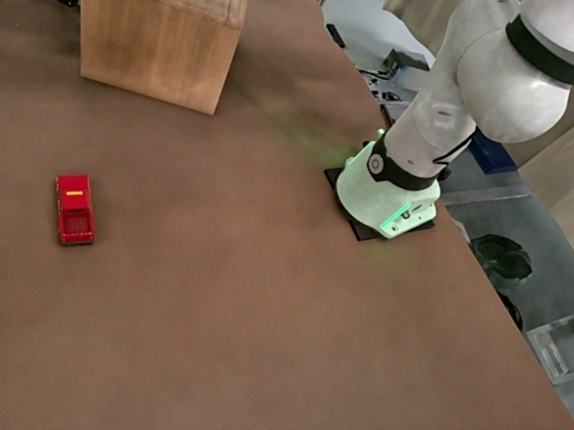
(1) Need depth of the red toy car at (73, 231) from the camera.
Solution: 23.6 inches
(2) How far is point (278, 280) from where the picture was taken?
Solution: 28.0 inches
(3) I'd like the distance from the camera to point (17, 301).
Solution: 21.2 inches
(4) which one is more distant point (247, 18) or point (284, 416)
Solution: point (247, 18)
